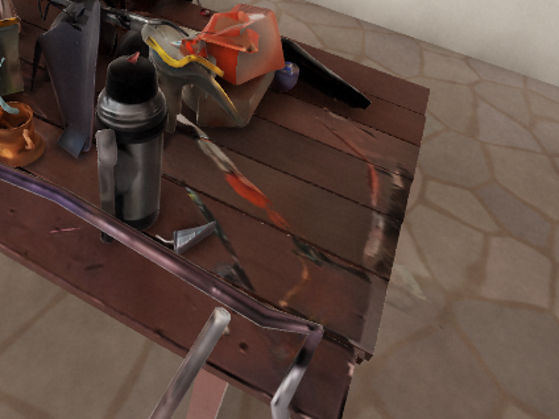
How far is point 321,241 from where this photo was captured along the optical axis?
76.1cm

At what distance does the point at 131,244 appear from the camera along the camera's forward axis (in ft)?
1.791

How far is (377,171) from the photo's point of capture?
2.897 ft

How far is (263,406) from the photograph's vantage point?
1366 mm

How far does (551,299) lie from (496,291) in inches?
7.78

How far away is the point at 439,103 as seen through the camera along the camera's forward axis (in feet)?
7.873

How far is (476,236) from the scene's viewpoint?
6.231 ft

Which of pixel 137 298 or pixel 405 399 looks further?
pixel 405 399

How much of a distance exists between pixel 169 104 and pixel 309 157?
278 mm

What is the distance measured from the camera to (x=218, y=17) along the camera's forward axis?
0.749 m

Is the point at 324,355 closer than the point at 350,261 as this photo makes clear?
Yes

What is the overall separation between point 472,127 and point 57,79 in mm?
2063

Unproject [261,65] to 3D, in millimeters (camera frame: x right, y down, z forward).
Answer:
(-36, -278, 832)

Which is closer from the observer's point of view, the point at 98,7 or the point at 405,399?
the point at 98,7

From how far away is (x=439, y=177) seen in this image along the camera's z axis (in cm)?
205.8

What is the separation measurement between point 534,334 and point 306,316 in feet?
4.253

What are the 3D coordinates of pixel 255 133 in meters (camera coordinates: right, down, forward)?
(-0.051, -0.155, 0.874)
